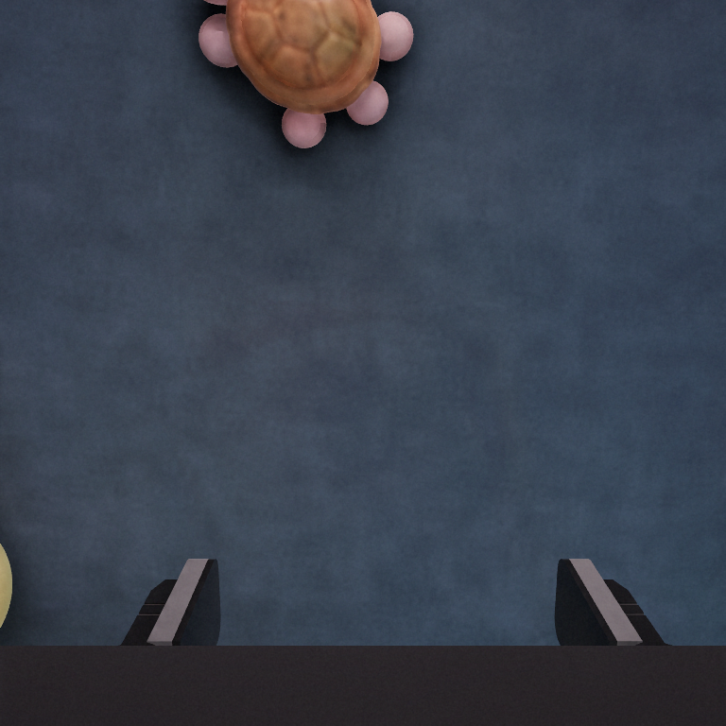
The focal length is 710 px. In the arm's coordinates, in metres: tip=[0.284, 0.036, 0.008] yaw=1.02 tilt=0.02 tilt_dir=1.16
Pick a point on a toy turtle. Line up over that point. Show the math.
Toy turtle: pixel (294, 48)
Where the gripper would land: (374, 449)
Gap right in the picture ≈ -0.028 m
Gap up in the picture ≈ 0.145 m
Picture right, in the arm's axes = (cos(yaw), sin(yaw)) = (cos(1.02), sin(1.02)) = (0.523, 0.852)
Picture up, in the arm's axes = (-sin(yaw), cos(yaw)) = (-0.852, 0.523)
Move = gap right × picture right + gap up × picture up = -0.028 × (0.523, 0.852) + 0.145 × (-0.852, 0.523) = (-0.138, 0.052) m
Goal = tip + move = (0.284, 0.036) + (-0.138, 0.052) = (0.146, 0.088) m
Distance to move = √((-0.138)² + 0.052²) = 0.147 m
Lined up already (within 0.02 m)? 0.147 ≥ 0.02, so no
